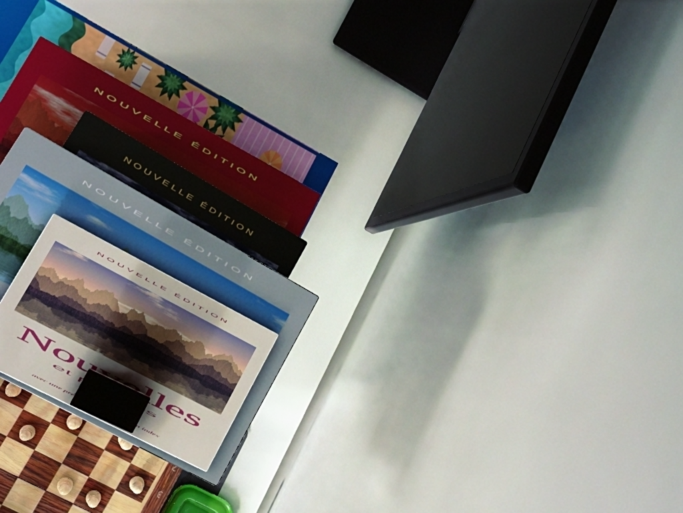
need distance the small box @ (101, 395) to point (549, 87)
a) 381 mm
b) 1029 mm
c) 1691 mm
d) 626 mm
a) 381 mm
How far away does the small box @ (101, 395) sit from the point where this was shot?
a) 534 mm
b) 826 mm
a) 534 mm
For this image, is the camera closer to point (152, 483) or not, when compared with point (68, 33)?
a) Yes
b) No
b) No
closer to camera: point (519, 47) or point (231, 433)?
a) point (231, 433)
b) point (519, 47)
a) point (231, 433)
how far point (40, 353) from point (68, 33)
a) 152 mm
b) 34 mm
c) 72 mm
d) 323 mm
d) 323 mm
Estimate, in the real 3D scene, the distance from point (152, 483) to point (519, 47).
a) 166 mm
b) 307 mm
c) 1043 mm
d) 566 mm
d) 566 mm
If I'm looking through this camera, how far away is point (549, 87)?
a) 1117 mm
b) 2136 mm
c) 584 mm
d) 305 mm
c) 584 mm
